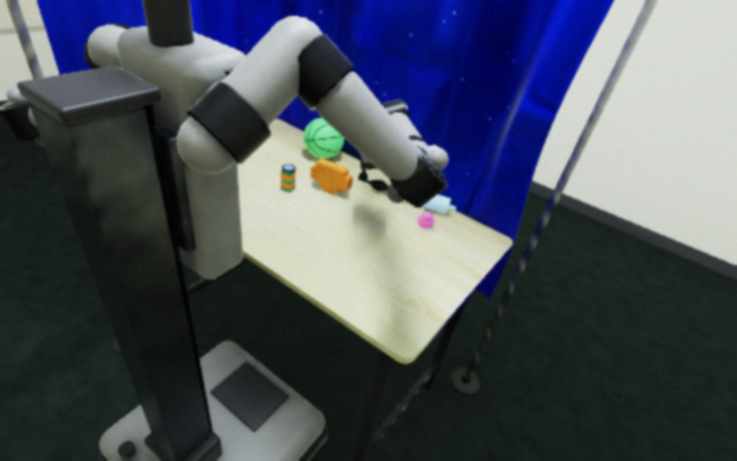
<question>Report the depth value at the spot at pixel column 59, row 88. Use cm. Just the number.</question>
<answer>52.2</answer>
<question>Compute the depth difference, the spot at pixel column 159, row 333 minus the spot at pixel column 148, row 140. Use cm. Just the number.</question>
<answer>19.3</answer>
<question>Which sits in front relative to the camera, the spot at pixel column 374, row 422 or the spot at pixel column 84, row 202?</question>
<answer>spot at pixel column 84, row 202</answer>
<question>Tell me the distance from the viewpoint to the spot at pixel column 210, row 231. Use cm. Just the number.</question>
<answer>72.6</answer>
